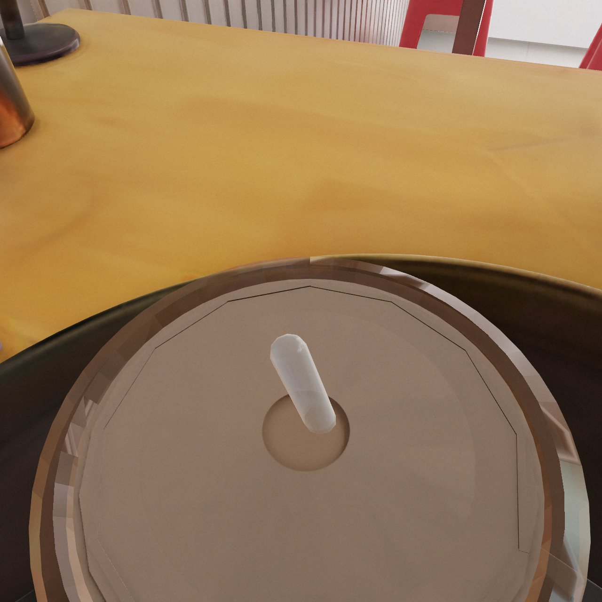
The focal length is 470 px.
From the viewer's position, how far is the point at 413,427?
0.085 m

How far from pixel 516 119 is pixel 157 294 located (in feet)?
0.947

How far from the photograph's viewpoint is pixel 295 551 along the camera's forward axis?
7.1 centimetres

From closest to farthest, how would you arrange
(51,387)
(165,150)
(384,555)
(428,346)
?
(384,555) → (428,346) → (51,387) → (165,150)

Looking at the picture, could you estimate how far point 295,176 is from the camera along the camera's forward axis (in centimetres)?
28.4

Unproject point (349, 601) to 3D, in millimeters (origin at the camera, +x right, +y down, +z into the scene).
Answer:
(7, 43, 67)

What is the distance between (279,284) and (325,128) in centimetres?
24.3

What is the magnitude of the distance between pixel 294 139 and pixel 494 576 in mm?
289

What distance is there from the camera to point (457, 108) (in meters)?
0.342

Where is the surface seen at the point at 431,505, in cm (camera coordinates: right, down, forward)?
(2.1, 3.3, 7.6)

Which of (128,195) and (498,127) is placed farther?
(498,127)

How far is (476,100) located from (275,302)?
1.039 ft

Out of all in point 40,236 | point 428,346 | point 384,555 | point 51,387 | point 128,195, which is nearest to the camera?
point 384,555

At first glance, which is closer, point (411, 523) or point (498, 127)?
point (411, 523)

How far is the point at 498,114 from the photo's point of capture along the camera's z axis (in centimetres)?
33.6

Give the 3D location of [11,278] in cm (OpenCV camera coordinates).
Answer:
(-14.1, -1.1, 22.6)

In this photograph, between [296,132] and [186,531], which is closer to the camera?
[186,531]

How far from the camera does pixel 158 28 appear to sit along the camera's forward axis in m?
0.465

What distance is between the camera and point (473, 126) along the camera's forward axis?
1.063 feet

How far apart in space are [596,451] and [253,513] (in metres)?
0.140

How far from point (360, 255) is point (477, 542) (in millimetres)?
126

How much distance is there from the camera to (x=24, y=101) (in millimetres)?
315

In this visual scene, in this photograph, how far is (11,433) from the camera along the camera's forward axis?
161 mm
